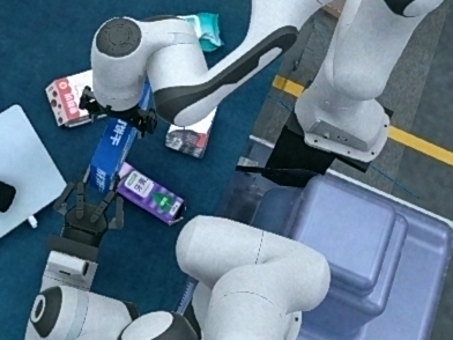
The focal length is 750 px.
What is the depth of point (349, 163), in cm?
171.5
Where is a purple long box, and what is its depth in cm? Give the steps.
Pixel: (141, 186)
Edges: (142, 208), (157, 183)
Apparent size = sqrt((157 - 142)**2 + (208 - 183)**2) = 29 px
Actual size ~ 6.1 cm
Distance from the camera = focal length * actual size / apparent size = 750 * 6.1 / 29 = 157.8 cm
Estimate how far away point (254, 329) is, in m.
0.97
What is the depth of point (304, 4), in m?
1.11
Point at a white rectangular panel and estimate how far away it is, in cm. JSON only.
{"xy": [12, 143], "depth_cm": 150.8}
